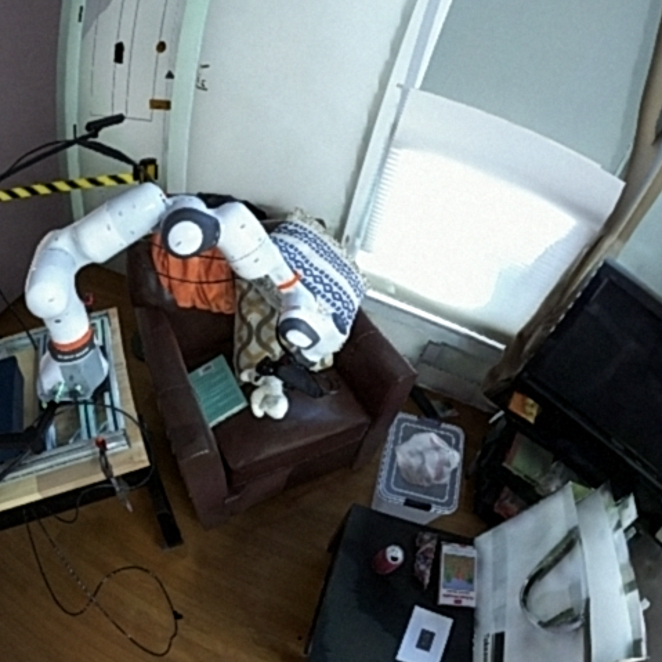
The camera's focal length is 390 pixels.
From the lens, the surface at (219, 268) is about 4 ft away.
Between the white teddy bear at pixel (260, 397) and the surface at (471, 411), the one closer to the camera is the white teddy bear at pixel (260, 397).
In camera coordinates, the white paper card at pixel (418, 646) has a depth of 3 ft.
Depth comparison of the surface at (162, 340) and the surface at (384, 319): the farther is the surface at (384, 319).
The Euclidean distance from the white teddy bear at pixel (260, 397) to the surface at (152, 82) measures 6 ft.
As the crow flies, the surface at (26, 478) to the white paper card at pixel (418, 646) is 4 ft.
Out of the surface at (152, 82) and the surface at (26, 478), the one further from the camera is the surface at (152, 82).
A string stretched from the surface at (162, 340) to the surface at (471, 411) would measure 6 ft.
